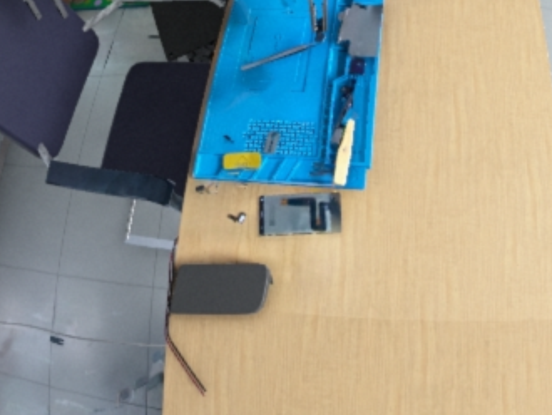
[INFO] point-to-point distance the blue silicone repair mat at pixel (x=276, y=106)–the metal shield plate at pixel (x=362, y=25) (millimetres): 227
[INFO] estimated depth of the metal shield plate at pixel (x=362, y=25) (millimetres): 861
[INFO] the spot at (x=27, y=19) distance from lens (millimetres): 971
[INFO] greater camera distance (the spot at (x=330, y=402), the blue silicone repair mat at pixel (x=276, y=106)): blue silicone repair mat at pixel (x=276, y=106)
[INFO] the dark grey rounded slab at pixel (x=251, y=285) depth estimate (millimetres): 756
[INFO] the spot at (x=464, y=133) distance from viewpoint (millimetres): 783
